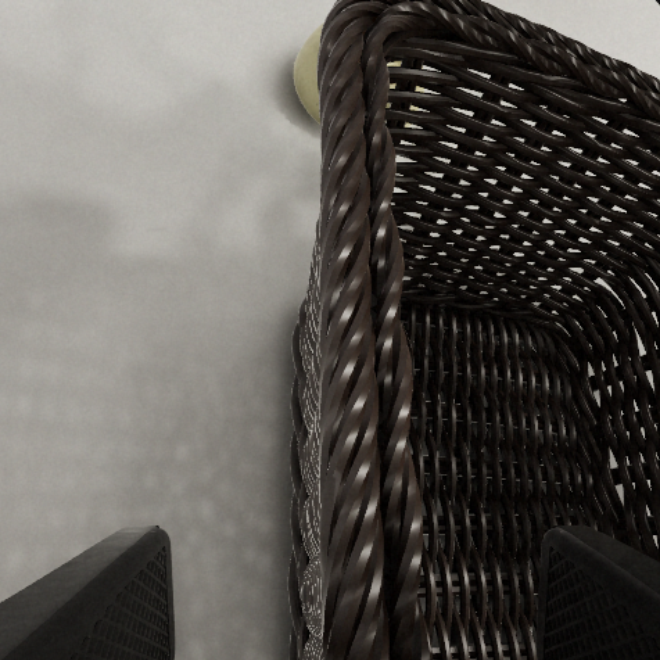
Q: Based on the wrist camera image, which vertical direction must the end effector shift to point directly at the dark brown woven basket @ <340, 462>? up
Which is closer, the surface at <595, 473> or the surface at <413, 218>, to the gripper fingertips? surface at <413, 218>
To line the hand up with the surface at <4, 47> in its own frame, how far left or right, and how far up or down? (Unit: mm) left by 131; up by 124
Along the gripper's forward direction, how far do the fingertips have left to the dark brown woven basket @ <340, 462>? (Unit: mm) 7
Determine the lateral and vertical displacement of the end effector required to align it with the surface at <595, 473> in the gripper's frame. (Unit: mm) right by 103; down by 43
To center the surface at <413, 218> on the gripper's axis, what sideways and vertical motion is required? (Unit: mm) right by 27; up by 56
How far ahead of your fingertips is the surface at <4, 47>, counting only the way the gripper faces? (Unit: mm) 167
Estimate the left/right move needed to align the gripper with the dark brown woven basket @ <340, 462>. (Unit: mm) left by 2
